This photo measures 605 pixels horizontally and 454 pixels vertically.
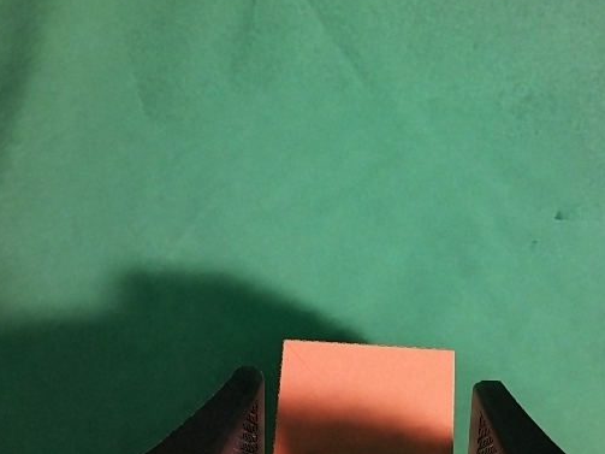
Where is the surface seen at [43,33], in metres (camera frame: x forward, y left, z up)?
(0.194, 0.085, 0.065)

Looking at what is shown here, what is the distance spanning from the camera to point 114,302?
169 millimetres

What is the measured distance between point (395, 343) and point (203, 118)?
9.2 cm

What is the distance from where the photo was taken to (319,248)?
0.165 m

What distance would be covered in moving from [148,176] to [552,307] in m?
0.127

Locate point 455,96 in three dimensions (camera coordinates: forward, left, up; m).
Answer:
(0.172, -0.049, 0.041)

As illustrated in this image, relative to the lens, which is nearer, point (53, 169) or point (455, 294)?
point (455, 294)

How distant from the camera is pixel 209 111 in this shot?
0.181 meters

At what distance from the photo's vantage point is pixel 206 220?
172 mm

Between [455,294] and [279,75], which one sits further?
[279,75]

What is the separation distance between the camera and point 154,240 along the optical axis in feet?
0.566

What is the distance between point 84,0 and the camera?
19.7 cm

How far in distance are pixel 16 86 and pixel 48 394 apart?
9.8cm

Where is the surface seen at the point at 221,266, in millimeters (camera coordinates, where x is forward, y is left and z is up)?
(167, 23, -12)

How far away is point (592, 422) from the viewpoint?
5.66 inches

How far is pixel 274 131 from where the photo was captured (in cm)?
17.7

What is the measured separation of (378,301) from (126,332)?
73 mm

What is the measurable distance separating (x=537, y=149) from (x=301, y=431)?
0.115 meters

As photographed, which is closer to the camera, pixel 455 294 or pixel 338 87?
pixel 455 294

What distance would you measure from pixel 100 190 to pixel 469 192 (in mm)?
113

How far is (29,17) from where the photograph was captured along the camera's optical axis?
197mm
